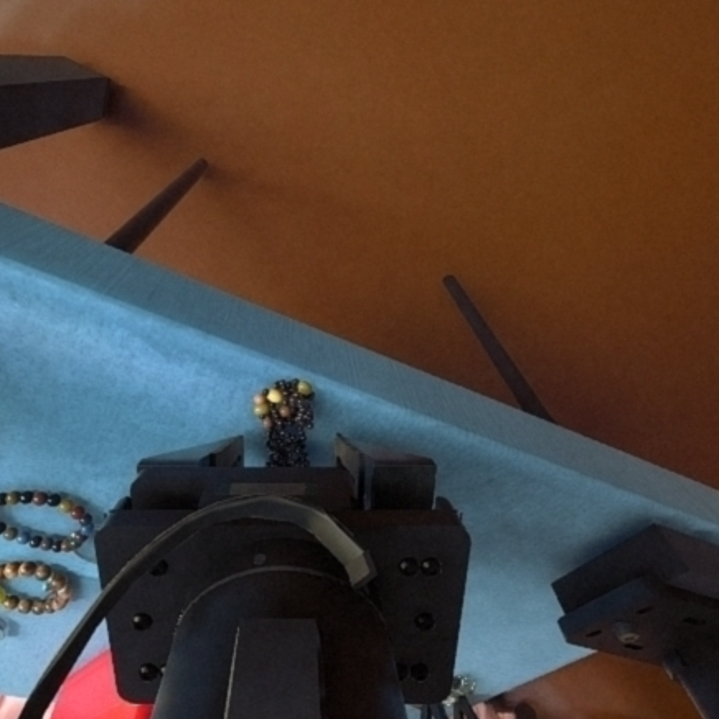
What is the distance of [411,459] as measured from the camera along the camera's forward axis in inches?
5.63

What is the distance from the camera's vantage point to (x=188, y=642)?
8.7cm

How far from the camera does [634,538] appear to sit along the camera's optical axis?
0.27m

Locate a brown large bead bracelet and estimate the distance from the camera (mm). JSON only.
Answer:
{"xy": [23, 606], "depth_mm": 291}

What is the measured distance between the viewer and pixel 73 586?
0.966 feet

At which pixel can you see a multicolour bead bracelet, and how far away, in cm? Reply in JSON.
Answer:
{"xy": [35, 541], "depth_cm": 24.2}

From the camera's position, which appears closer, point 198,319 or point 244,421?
point 198,319

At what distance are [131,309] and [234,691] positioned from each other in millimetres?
146

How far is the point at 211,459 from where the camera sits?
0.14m

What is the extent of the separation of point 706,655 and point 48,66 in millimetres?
748

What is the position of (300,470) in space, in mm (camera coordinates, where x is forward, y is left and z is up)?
(130, 20, -36)

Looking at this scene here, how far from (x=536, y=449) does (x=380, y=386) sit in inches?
4.09

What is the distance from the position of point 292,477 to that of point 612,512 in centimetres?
23.7

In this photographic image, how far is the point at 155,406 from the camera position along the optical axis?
0.634 feet

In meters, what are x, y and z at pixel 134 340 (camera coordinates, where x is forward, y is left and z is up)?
(0.169, 0.103, 0.008)

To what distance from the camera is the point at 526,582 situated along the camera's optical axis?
0.33 m

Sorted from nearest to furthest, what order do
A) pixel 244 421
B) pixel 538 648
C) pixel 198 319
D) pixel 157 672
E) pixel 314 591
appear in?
pixel 314 591, pixel 157 672, pixel 198 319, pixel 244 421, pixel 538 648

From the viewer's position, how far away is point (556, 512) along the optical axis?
277 mm

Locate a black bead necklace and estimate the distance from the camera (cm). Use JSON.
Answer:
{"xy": [289, 413], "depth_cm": 19.9}

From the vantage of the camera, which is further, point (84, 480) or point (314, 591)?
point (84, 480)
